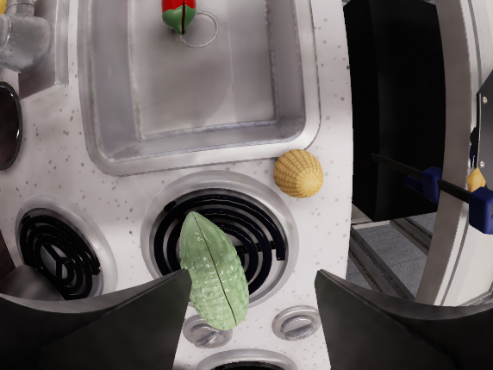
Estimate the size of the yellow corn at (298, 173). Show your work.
True size ≈ 3.4 cm
Endpoints: (298, 149), (298, 198)
Apparent size = 198 - 149 = 49 px
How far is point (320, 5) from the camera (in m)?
0.147
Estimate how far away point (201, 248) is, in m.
0.147
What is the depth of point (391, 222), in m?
0.658
